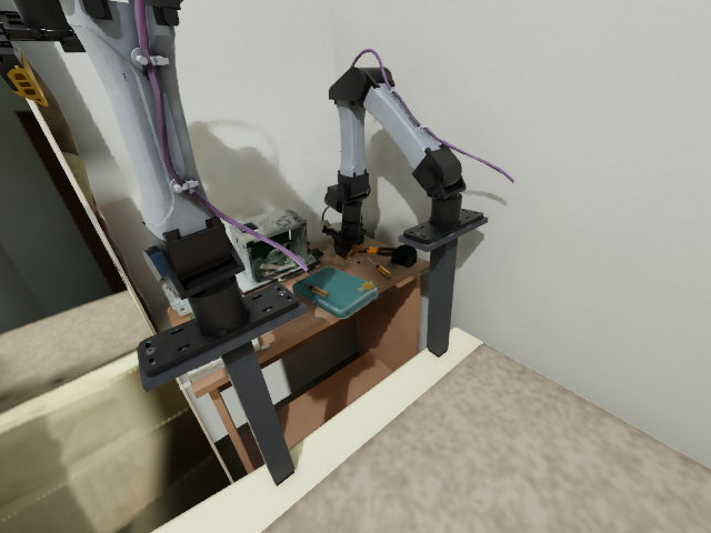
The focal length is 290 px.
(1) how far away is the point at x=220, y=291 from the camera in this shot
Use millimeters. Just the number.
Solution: 355
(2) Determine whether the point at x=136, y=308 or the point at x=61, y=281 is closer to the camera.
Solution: point at x=61, y=281
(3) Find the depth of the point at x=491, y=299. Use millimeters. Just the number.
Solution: 825
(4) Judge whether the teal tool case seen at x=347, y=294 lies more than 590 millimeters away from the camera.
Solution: yes
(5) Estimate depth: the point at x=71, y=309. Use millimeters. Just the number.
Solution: 613
